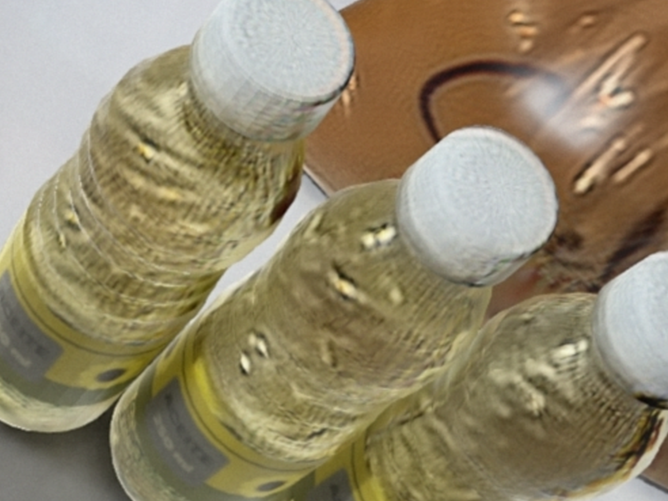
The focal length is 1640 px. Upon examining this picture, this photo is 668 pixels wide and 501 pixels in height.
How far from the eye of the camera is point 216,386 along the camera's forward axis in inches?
15.28

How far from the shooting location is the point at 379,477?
39.9cm

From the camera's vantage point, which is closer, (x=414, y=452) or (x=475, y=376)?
(x=475, y=376)

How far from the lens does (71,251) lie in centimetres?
36.9

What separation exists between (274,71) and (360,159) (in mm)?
184

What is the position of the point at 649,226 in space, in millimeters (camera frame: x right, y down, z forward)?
(86, -7, 447)

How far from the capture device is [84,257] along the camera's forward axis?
0.367m

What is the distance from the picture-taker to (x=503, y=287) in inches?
18.99

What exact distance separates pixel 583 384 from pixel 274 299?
7.0 centimetres

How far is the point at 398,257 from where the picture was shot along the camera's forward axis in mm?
338

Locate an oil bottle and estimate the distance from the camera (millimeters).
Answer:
[291, 333], 359 millimeters

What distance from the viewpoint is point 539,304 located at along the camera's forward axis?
1.200 ft

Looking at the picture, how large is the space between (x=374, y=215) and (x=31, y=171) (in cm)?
16.7

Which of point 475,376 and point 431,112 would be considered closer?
point 475,376

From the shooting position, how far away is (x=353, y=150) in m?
0.495

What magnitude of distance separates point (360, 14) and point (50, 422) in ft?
0.535

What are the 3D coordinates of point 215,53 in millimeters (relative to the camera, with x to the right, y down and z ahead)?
(-23, -38, 314)

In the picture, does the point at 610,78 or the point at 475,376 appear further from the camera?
the point at 610,78
